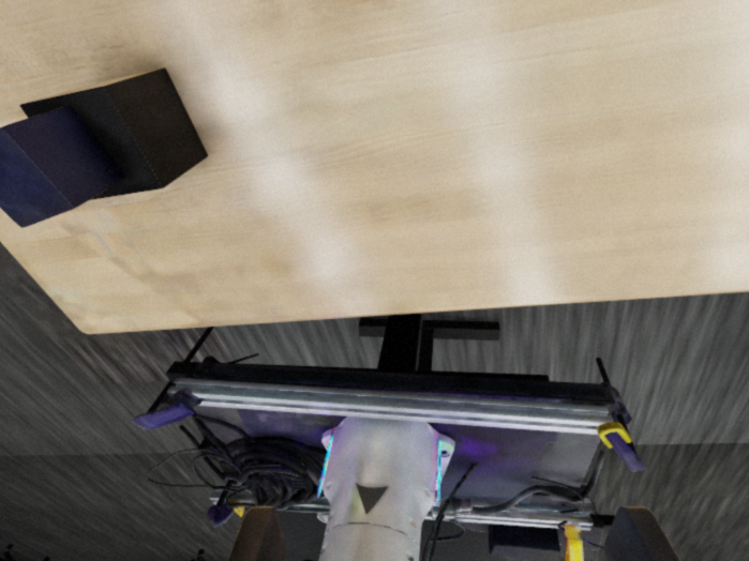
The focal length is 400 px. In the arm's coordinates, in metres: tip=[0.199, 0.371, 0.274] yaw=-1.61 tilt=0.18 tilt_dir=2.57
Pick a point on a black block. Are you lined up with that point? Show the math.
Black block: at (126, 118)
Going straight down, the gripper lands at: (452, 159)
Offset right in the picture ~ -0.213 m
Offset up in the picture ~ 0.043 m
Picture right, in the arm's axes = (cos(yaw), sin(yaw)) = (cos(-1.61), sin(-1.61)) = (-0.039, -0.999)
Picture up, in the arm's axes = (-sin(yaw), cos(yaw)) = (0.999, -0.039)
Move = offset right * picture right + offset up * picture up = -0.213 * (-0.039, -0.999) + 0.043 * (0.999, -0.039) = (0.051, 0.211) m
Target = tip + move = (0.199, 0.371) + (0.051, 0.211) = (0.250, 0.582) m
Distance to move = sqrt(0.051**2 + 0.211**2) = 0.217 m
Lined up (within 0.02 m)? 0.217 >= 0.02, so no
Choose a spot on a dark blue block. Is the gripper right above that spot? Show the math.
Dark blue block: at (35, 180)
Going straight down, the gripper lands at: (452, 159)
Offset right in the picture ~ -0.244 m
Offset up in the picture ~ 0.021 m (measured in the arm's xy plane; from this camera angle, the point appears below the landing spot)
Picture right, in the arm's axes = (cos(yaw), sin(yaw)) = (cos(-1.61), sin(-1.61)) = (-0.039, -0.999)
Picture up, in the arm's axes = (-sin(yaw), cos(yaw)) = (0.999, -0.039)
Move = offset right * picture right + offset up * picture up = -0.244 * (-0.039, -0.999) + 0.021 * (0.999, -0.039) = (0.030, 0.243) m
Target = tip + move = (0.199, 0.371) + (0.030, 0.243) = (0.229, 0.614) m
Distance to move = sqrt(0.030**2 + 0.243**2) = 0.245 m
Lined up (within 0.02 m)? 0.245 >= 0.02, so no
